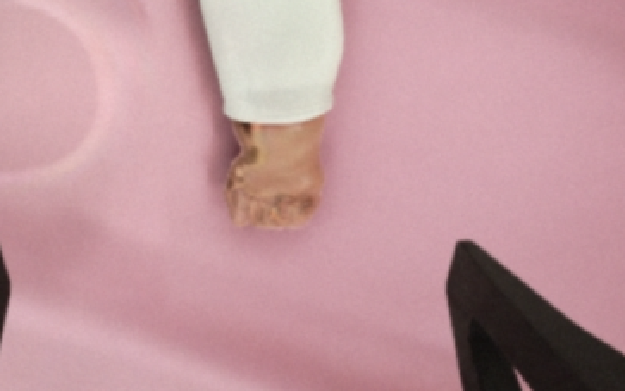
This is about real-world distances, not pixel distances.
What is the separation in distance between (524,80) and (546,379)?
0.21m

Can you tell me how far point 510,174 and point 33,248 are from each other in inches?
9.00

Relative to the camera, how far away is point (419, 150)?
30.0 cm

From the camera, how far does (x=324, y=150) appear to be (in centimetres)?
30.3

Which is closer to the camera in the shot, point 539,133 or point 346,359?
point 539,133

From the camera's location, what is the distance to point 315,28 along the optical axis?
0.801 feet

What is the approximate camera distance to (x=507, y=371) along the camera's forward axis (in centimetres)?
12.7

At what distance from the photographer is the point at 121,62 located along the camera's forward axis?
11.46 inches

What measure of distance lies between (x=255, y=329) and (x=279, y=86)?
139 mm

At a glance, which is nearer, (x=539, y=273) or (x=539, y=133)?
(x=539, y=133)

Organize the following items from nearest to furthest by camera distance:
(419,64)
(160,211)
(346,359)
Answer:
(419,64), (160,211), (346,359)

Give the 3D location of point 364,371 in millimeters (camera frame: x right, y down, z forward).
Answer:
(24, 85, 344)

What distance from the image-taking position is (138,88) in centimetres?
29.6

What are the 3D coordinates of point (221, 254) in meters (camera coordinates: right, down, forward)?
(-0.044, 0.028, 0.327)

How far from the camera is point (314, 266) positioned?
326mm

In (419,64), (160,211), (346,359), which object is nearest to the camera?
(419,64)

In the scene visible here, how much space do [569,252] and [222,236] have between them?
0.16 metres

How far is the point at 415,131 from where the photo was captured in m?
0.30

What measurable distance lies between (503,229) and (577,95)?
66 mm

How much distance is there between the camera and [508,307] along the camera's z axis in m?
0.11

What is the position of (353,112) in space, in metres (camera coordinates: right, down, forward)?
(0.018, -0.036, 0.294)

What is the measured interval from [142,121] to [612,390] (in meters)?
0.25
